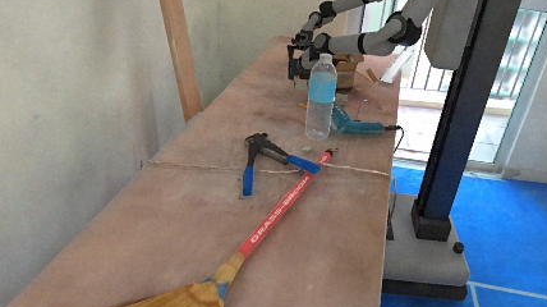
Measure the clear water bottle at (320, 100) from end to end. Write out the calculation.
True size ≈ 23.2 cm
Opposite edges: (316, 140), (324, 63)
Apparent size = √((324 − 316)² + (140 − 63)²) = 77 px
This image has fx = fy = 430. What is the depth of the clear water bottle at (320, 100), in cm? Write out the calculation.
Depth = focal length × true size / apparent size = 430 × 23.2 / 77 = 129.6 cm
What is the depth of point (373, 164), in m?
1.204
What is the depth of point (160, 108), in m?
1.606
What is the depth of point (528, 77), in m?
2.273
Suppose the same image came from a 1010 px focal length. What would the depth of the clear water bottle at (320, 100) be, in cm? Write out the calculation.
Depth = focal length × true size / apparent size = 1010 × 23.2 / 77 = 304.3 cm
